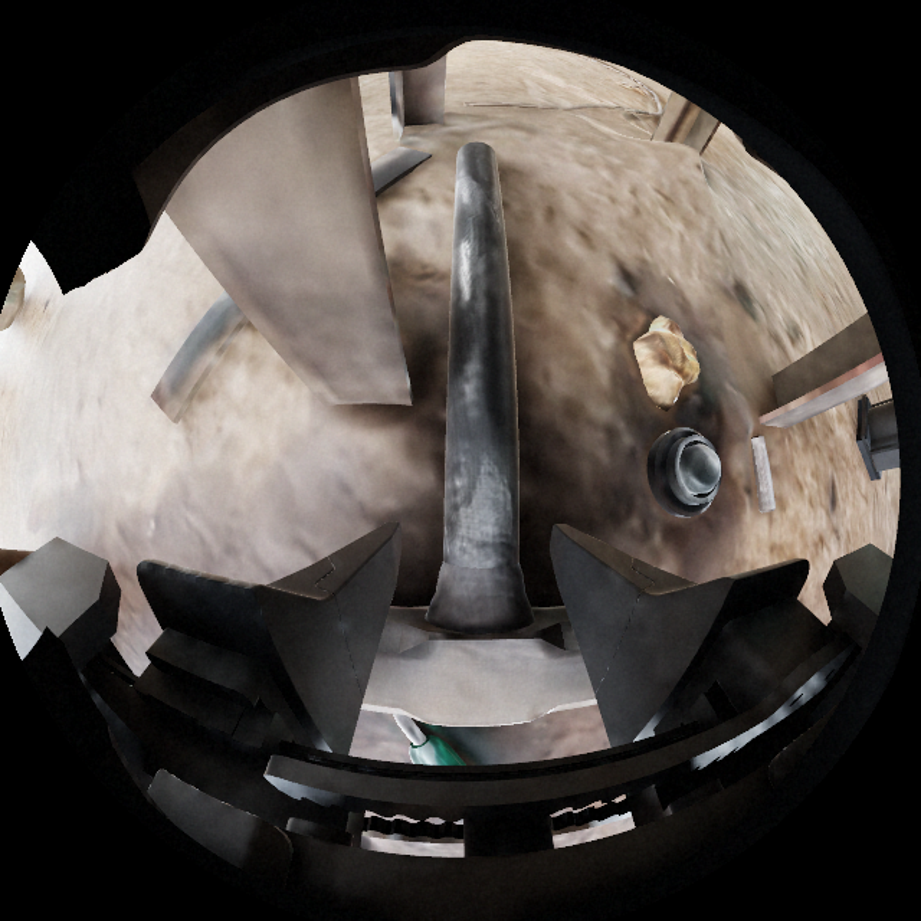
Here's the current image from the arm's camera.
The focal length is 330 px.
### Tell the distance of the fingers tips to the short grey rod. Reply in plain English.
0.167 metres, roughly.

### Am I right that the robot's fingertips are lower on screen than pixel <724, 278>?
Yes.

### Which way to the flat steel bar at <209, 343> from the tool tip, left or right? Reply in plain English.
That's left.

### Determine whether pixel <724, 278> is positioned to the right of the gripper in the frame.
Yes.

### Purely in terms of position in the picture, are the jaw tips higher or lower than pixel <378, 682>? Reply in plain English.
The jaw tips are higher in the picture.

